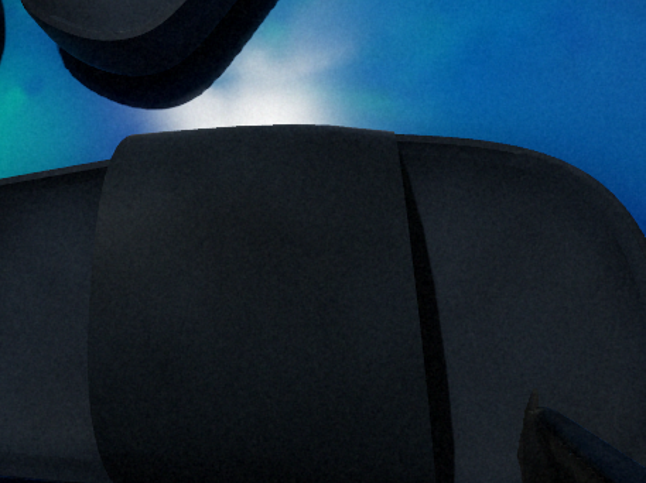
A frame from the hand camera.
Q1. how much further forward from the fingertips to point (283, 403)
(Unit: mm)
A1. 19mm from the fingertips.

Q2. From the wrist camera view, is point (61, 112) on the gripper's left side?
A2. Yes

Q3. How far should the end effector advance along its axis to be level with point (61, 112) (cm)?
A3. About 13.1cm, forward only.

